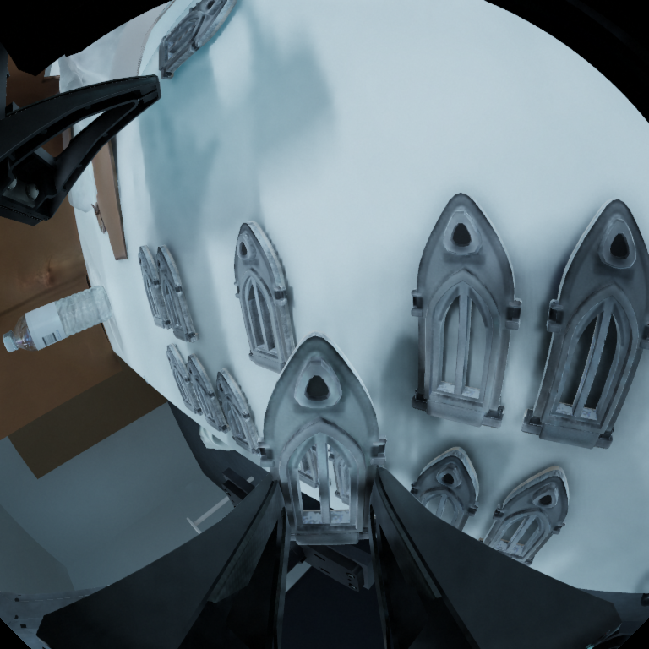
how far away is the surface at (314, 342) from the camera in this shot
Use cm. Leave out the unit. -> 6.9
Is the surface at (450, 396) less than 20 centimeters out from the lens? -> yes
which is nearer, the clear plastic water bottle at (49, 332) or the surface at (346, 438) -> surface at (346, 438)
